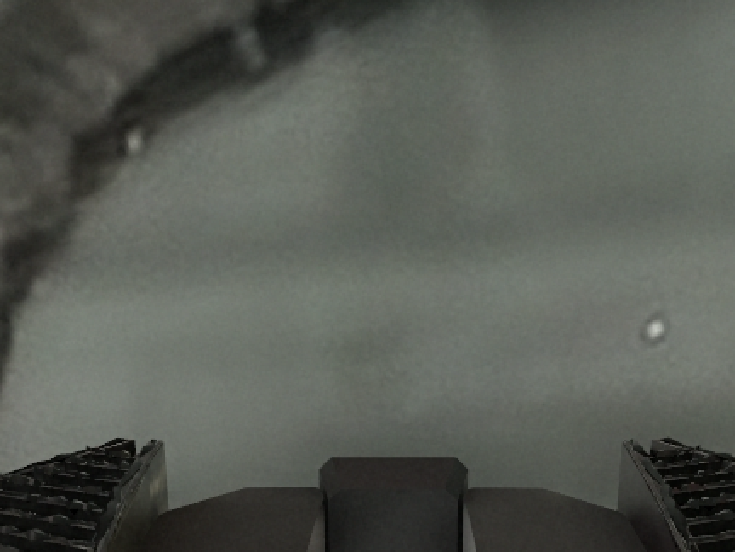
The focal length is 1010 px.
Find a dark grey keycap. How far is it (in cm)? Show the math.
Pixel: (405, 537)
Edges: (324, 530), (462, 530)
Span in the image = 462 - 324 = 138 px
Real span ≈ 1.5 cm
Distance = focal length * real span / span in the image = 1010 * 1.5 / 138 = 11.0 cm
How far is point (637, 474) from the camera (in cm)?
9.6
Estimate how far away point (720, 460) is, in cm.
9.8
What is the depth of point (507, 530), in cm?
9.7
